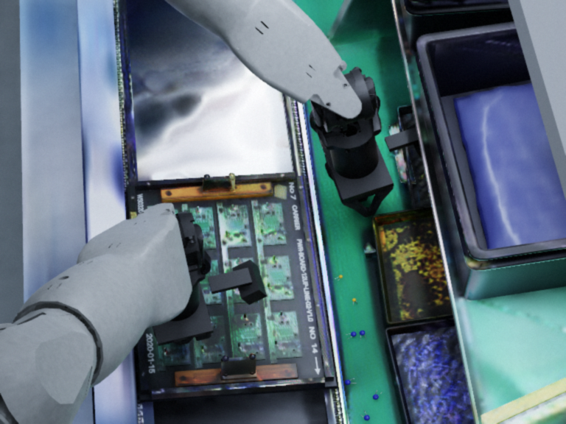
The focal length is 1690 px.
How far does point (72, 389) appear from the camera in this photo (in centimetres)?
145.2

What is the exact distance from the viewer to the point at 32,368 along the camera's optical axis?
1.42 metres

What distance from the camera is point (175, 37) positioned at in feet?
8.24

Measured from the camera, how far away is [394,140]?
208.4 centimetres

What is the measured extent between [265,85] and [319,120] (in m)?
0.48

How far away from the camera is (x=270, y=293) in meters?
2.10

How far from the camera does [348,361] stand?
2047 mm

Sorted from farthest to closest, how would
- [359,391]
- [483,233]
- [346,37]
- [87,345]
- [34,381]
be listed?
[346,37], [359,391], [483,233], [87,345], [34,381]

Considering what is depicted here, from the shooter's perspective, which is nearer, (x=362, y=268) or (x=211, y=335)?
(x=211, y=335)

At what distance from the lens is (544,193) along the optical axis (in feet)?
6.19

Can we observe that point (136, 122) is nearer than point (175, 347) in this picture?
No

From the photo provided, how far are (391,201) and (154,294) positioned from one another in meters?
0.56

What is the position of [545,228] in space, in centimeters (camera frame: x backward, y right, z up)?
(-185.6, 28.8, -1.8)

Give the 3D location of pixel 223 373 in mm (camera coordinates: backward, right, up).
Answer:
(-2014, -71, -192)

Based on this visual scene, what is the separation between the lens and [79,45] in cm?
233.8

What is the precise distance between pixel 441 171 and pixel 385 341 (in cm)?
25.1

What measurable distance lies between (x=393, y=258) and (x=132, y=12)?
663mm
